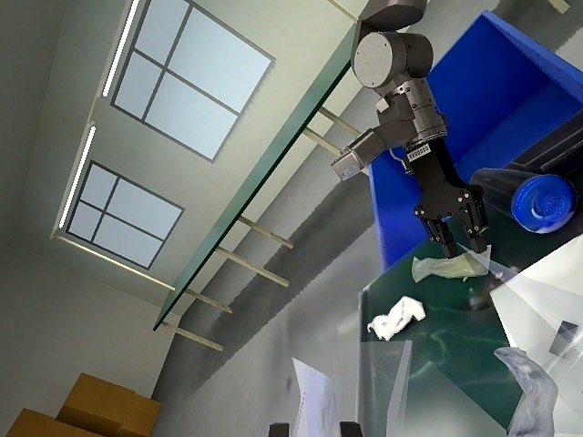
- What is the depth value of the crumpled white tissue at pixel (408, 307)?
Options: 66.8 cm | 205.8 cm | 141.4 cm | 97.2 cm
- 66.8 cm
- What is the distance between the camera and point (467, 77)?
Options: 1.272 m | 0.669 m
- 1.272 m
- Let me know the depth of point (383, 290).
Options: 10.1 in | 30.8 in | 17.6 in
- 30.8 in
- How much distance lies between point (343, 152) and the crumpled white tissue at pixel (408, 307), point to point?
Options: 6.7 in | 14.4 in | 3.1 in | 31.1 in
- 14.4 in
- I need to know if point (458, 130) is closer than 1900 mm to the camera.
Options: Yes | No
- Yes
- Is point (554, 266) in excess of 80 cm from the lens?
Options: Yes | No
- No
